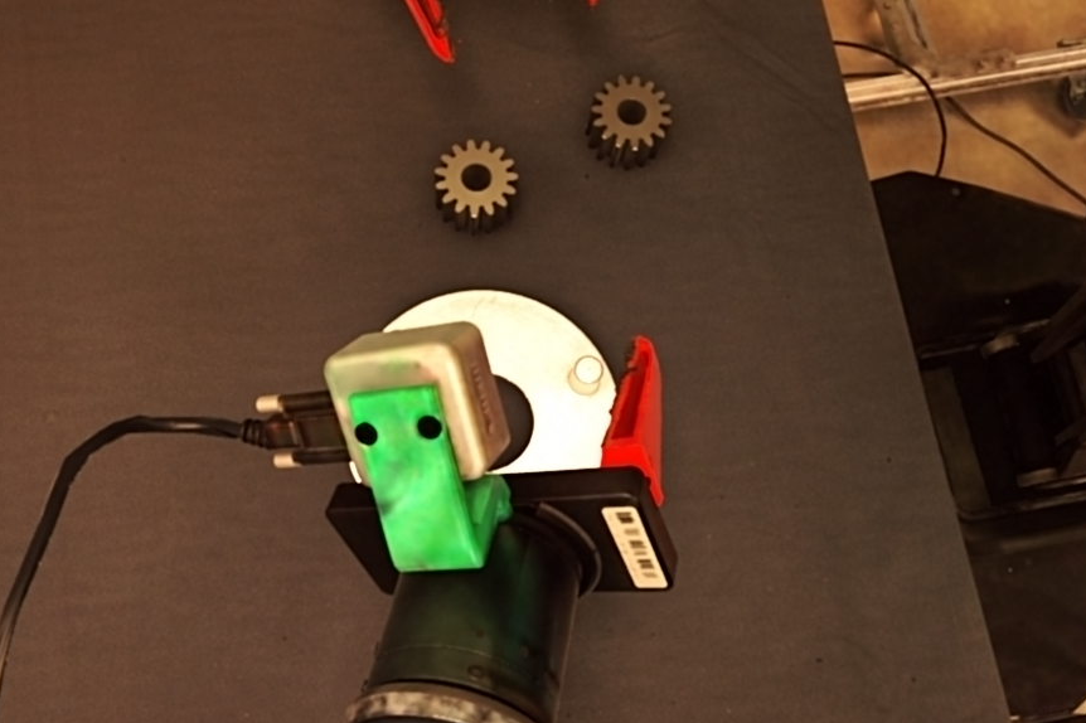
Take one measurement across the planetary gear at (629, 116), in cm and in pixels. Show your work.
Real size ≈ 4.4 cm
Edges: (611, 168), (640, 86)
Apparent size = √((640 - 611)² + (168 - 86)²) = 87 px
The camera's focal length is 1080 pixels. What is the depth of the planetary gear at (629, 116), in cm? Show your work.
Distance from the camera = focal length × real size / apparent size = 1080 × 4.4 / 87 = 54.6 cm
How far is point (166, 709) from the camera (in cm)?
50.5
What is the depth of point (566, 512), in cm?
33.2
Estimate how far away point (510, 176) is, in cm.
54.8
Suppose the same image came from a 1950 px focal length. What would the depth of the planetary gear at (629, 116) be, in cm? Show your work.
Distance from the camera = focal length × real size / apparent size = 1950 × 4.4 / 87 = 98.6 cm
